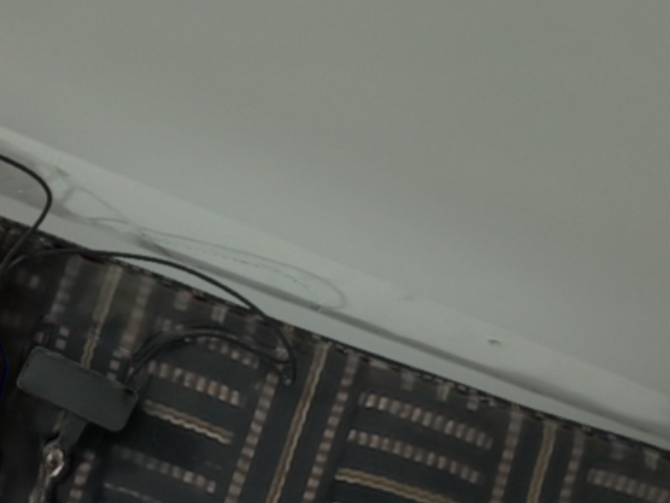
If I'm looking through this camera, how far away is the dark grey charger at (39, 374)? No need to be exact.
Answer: Roughly 88 centimetres
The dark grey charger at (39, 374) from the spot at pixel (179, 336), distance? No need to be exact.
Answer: Roughly 9 centimetres
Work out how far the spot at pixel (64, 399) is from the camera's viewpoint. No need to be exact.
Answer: Roughly 88 centimetres
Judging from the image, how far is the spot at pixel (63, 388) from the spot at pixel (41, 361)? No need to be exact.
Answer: Roughly 2 centimetres
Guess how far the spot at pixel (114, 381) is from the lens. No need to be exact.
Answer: Roughly 89 centimetres
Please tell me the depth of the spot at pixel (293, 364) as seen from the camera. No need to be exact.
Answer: Roughly 88 centimetres
